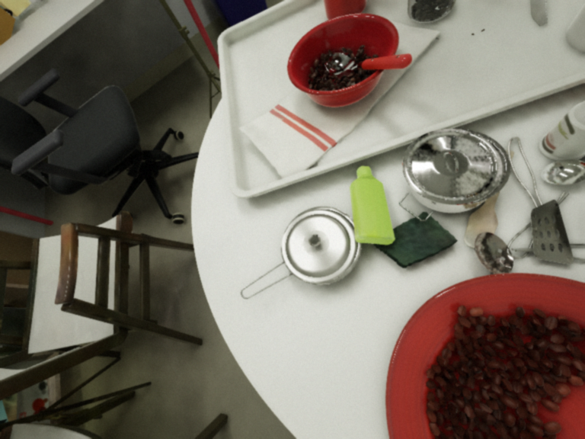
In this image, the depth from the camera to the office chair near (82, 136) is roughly one hundred fourteen centimetres.
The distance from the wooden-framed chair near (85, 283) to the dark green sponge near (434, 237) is one hundred nineteen centimetres.
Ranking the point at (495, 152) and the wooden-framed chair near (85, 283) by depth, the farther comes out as the wooden-framed chair near (85, 283).
